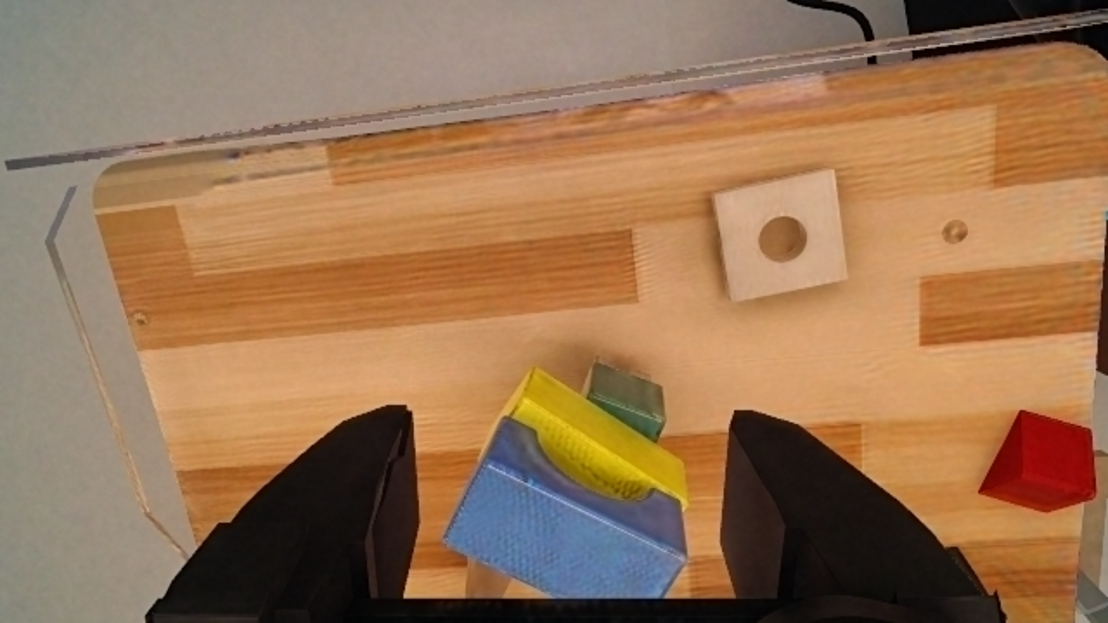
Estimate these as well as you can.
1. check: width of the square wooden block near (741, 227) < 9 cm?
Yes
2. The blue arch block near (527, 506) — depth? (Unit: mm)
187 mm
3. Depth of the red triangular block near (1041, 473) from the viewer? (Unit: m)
0.271 m
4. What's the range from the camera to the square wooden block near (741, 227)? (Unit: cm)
26.3 cm
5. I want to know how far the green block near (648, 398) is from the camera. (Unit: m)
0.250 m
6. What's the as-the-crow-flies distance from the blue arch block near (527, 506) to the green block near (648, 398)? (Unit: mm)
78 mm
